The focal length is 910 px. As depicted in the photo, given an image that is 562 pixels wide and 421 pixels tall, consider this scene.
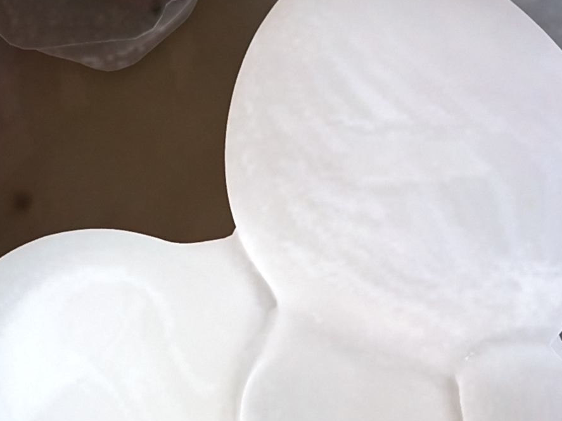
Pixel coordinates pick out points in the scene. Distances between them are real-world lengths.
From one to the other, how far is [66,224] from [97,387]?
9.1 centimetres

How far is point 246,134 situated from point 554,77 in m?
0.03

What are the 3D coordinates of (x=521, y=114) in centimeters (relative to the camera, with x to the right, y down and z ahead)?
(2.4, -0.9, 9.0)

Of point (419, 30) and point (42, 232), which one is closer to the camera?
point (419, 30)

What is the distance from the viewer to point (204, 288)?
0.11 metres

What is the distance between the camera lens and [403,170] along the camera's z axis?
0.09 m

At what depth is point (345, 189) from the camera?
3.55 inches

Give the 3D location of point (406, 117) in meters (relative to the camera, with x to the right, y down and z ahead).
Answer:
(0.012, -0.009, 0.089)

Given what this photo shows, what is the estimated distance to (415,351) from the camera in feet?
0.31

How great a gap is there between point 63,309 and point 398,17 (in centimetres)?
4.8

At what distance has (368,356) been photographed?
0.10 meters

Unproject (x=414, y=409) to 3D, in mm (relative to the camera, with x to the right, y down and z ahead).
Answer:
(14, 21, 95)

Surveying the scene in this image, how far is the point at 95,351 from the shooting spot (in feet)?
0.34

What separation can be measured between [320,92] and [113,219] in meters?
0.11

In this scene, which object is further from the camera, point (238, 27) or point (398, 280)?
point (238, 27)

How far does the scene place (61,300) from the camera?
0.10 meters

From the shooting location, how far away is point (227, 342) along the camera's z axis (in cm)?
10.7

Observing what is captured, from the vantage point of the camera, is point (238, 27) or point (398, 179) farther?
point (238, 27)

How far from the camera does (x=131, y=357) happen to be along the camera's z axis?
105 mm
